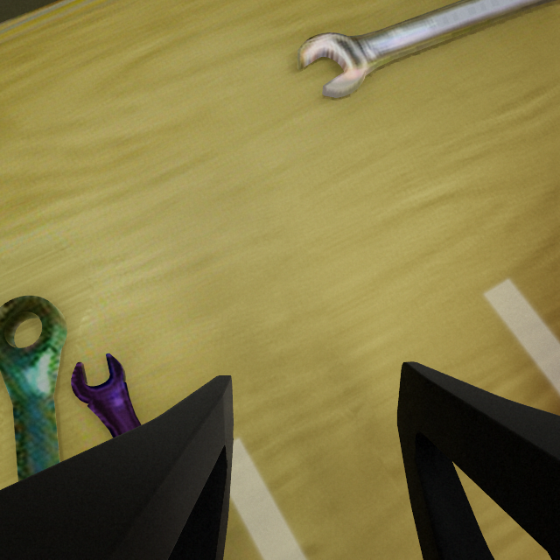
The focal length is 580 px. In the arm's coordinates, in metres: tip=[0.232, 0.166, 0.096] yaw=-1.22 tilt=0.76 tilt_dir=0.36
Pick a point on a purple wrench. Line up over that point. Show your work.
Purple wrench: at (115, 402)
Where the gripper would land: (303, 437)
Error right in the picture ~ -0.062 m
Error up in the picture ~ 0.011 m
Picture right, in the arm's axes = (cos(yaw), sin(yaw)) = (cos(-1.22), sin(-1.22)) = (0.344, -0.939)
Picture up, in the arm's axes = (-sin(yaw), cos(yaw)) = (0.939, 0.344)
Move = error right * picture right + error up * picture up = -0.062 * (0.344, -0.939) + 0.011 * (0.939, 0.344) = (-0.011, 0.062) m
Target = tip + move = (0.232, 0.166) + (-0.011, 0.062) = (0.221, 0.228) m
Distance to move = sqrt((-0.011)**2 + 0.062**2) = 0.063 m
Lined up before the move (within 0.02 m)? 0.063 >= 0.02, so no
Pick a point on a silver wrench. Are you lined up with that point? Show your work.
Silver wrench: at (446, 18)
Where the gripper would land: (303, 437)
Error right in the picture ~ 0.063 m
Error up in the picture ~ 0.172 m
Picture right, in the arm's axes = (cos(yaw), sin(yaw)) = (cos(-1.22), sin(-1.22)) = (0.344, -0.939)
Picture up, in the arm's axes = (-sin(yaw), cos(yaw)) = (0.939, 0.344)
Move = error right * picture right + error up * picture up = 0.063 * (0.344, -0.939) + 0.172 * (0.939, 0.344) = (0.183, 0.000) m
Target = tip + move = (0.232, 0.166) + (0.183, 0.000) = (0.415, 0.166) m
Distance to move = sqrt(0.183**2 + 0.000**2) = 0.183 m
Lined up (within 0.02 m)? 0.183 >= 0.02, so no
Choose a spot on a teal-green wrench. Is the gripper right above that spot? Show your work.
Teal-green wrench: at (19, 375)
Where the gripper would land: (303, 437)
Error right in the picture ~ -0.093 m
Error up in the picture ~ 0.018 m
Picture right, in the arm's axes = (cos(yaw), sin(yaw)) = (cos(-1.22), sin(-1.22)) = (0.344, -0.939)
Picture up, in the arm's axes = (-sin(yaw), cos(yaw)) = (0.939, 0.344)
Move = error right * picture right + error up * picture up = -0.093 * (0.344, -0.939) + 0.018 * (0.939, 0.344) = (-0.015, 0.094) m
Target = tip + move = (0.232, 0.166) + (-0.015, 0.094) = (0.217, 0.260) m
Distance to move = sqrt((-0.015)**2 + 0.094**2) = 0.095 m
Lined up (within 0.02 m)? 0.095 >= 0.02, so no
